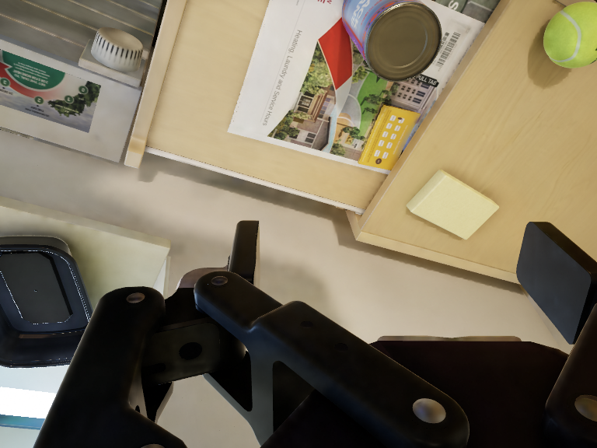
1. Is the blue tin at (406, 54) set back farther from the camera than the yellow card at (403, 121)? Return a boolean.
False
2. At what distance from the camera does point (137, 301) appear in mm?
105 mm.
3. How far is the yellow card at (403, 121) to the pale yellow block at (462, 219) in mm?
171 mm.
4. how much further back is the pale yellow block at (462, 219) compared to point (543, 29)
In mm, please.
141 mm.
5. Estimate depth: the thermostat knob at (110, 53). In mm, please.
625 mm.
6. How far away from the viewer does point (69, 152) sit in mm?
691 mm.
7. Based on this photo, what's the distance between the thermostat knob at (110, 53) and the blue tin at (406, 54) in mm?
390 mm.
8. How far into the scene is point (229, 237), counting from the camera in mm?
717 mm.
